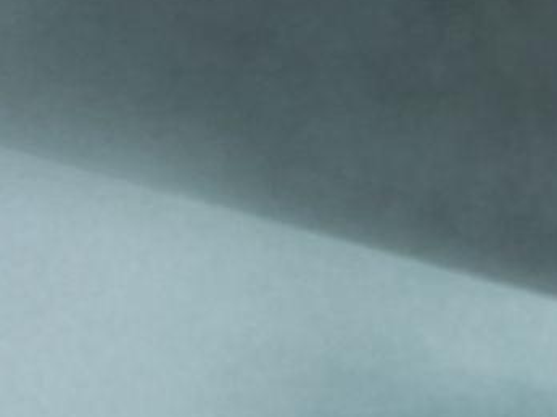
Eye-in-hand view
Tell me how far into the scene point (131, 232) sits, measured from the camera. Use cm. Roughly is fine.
97 cm
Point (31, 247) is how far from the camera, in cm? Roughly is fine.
96 cm
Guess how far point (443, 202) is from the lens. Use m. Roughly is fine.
0.99 m
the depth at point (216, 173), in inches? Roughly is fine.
39 in
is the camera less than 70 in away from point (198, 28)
yes
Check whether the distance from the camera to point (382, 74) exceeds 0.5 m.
yes
